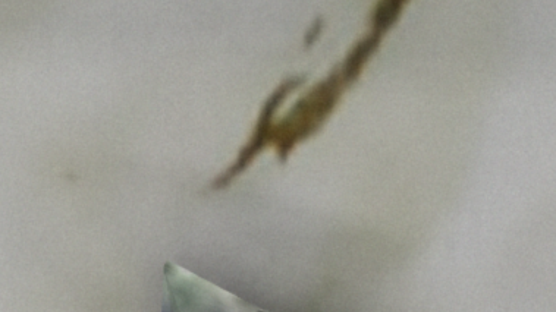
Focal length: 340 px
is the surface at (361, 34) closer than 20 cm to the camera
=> yes
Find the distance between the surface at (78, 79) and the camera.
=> 9.0 cm
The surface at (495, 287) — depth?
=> 11.4 cm
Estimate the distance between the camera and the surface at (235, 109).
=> 9.6 cm
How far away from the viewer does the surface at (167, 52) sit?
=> 9.2 cm
